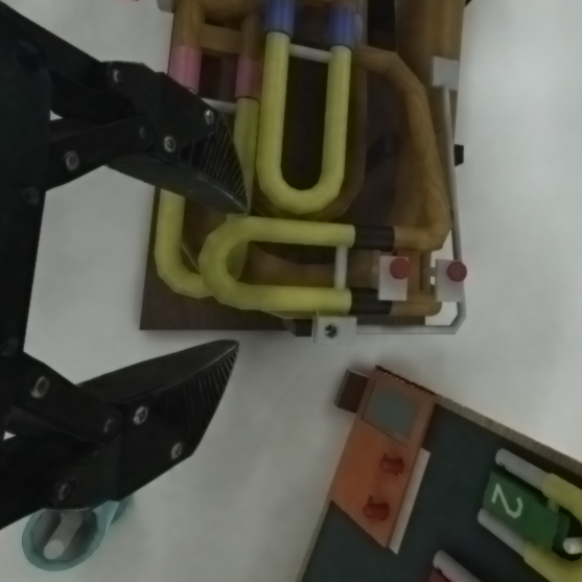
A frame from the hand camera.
Input: Which is the far one, the spot at (x=451, y=473) or the yellow u-shaped tube at (x=296, y=232)?
Output: The spot at (x=451, y=473)
Input: Is the orange panel at (x=387, y=423) at less than 0.8 m from the camera? Write 1 for yes and 0 for no.
Output: 1
Input: How far off is the spot at (x=482, y=546) from whoever took this picture?
Output: About 0.265 m
Input: Looking at this photo, what's the depth of the spot at (x=389, y=108)?
Output: About 0.369 m
Input: Quick one: depth of the spot at (x=512, y=17)?
Output: About 0.392 m
Input: Please report the distance between the lens and the spot at (x=507, y=406).
Output: About 0.410 m
